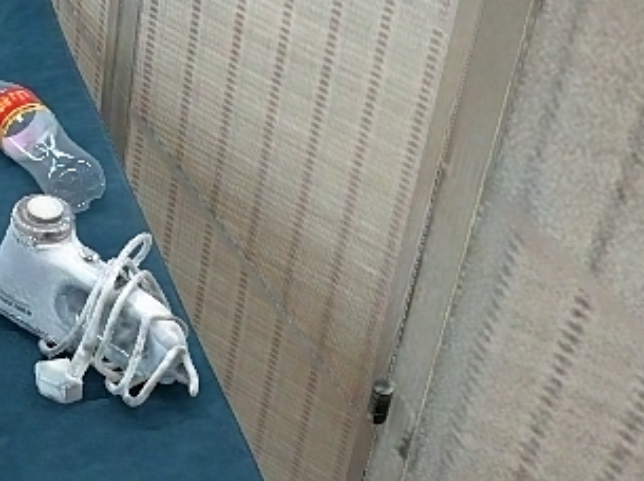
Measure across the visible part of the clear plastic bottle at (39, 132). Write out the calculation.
Real size ~ 6.0 cm
Edges: (12, 159), (55, 118)
Size in the image = sqrt((55 - 12)**2 + (159 - 118)**2) = 59 px
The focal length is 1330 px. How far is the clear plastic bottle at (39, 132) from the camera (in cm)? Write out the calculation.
Depth = focal length * real size / size in the image = 1330 * 6.0 / 59 = 135.3 cm
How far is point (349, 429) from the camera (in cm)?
174.8
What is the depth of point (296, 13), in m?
1.528
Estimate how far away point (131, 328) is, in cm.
117.5
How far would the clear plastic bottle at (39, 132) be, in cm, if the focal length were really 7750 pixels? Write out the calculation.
Depth = focal length * real size / size in the image = 7750 * 6.0 / 59 = 788.1 cm
